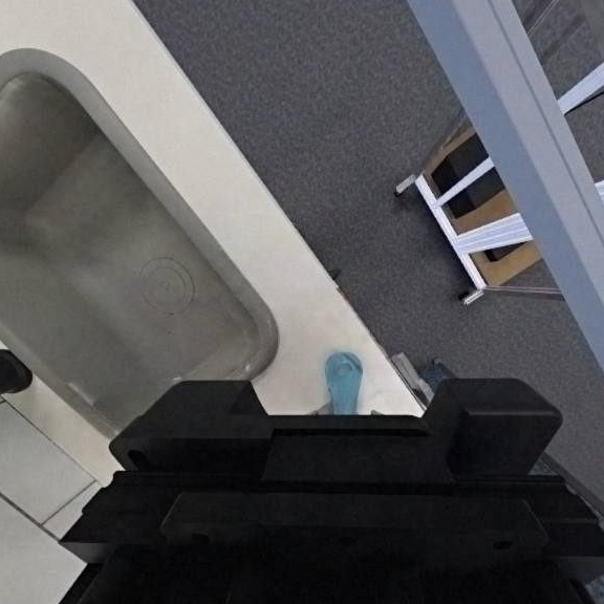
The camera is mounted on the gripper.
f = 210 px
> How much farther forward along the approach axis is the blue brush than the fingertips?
about 0.011 m
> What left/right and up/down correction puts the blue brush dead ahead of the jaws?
left: 0.004 m, up: 0.013 m
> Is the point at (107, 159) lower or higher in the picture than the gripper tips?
higher
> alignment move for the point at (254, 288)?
left: 0.065 m, up: 0.083 m
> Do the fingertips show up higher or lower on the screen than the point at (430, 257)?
lower
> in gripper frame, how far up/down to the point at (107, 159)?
up: 0.174 m
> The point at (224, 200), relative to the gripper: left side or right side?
left
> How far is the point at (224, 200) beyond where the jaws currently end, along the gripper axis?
about 0.052 m
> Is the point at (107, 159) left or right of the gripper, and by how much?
left: 0.215 m
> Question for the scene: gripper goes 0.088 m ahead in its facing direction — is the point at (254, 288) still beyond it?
no
